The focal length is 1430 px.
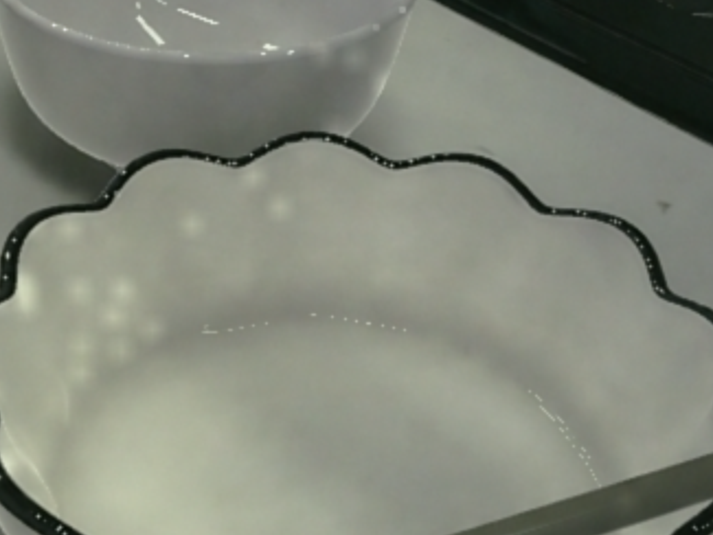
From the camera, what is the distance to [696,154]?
414 mm

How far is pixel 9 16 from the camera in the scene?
33.8cm

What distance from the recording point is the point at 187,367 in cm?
30.6

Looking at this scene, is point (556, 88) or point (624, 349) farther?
point (556, 88)

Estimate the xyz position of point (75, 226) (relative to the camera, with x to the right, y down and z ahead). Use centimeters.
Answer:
(-5.7, -0.8, 28.5)

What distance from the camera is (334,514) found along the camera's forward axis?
0.274 meters

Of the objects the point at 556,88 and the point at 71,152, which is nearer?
the point at 71,152

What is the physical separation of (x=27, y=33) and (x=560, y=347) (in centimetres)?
14.4

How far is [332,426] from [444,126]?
0.472ft

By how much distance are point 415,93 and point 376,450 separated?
0.166 m

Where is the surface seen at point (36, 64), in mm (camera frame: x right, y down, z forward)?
(-77, -49, 341)

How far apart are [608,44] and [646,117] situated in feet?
0.186

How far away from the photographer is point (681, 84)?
1.518 ft

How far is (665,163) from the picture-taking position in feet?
1.341

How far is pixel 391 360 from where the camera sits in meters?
0.314

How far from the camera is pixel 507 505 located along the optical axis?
0.282 metres

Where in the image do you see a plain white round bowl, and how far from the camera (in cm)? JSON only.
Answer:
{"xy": [163, 40], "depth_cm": 41.6}
